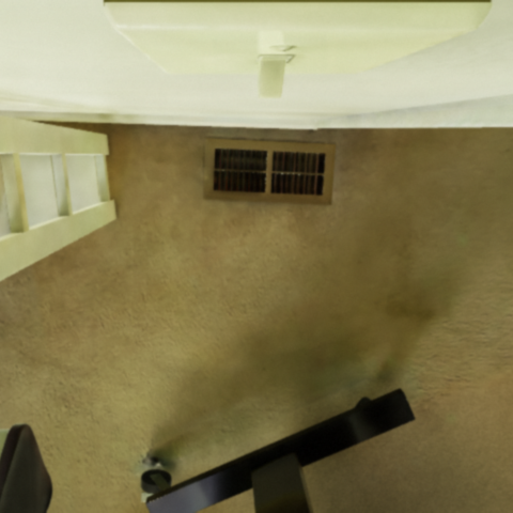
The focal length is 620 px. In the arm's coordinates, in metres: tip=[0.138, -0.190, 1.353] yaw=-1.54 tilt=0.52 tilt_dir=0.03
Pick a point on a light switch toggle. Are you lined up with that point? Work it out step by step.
Light switch toggle: at (275, 68)
Where the gripper would land: (237, 153)
Gap right in the image: about 0.004 m
Gap up in the image: about 0.064 m
Image right, in the arm's axes = (cos(yaw), sin(yaw)) = (cos(-1.54), sin(-1.54)) = (0.031, -1.000)
Image up, in the arm's axes = (-sin(yaw), cos(yaw)) = (1.000, 0.031)
Move = gap right * image right + gap up * image up = 0.004 * (0.031, -1.000) + 0.064 * (1.000, 0.031) = (0.064, -0.002) m
Goal = tip + move = (0.138, -0.190) + (0.064, -0.002) = (0.202, -0.192) m
Length of the move = sqrt(0.064^2 + (-0.002)^2) = 0.064 m
Lined up (within 0.02 m)? 0.064 >= 0.02, so no
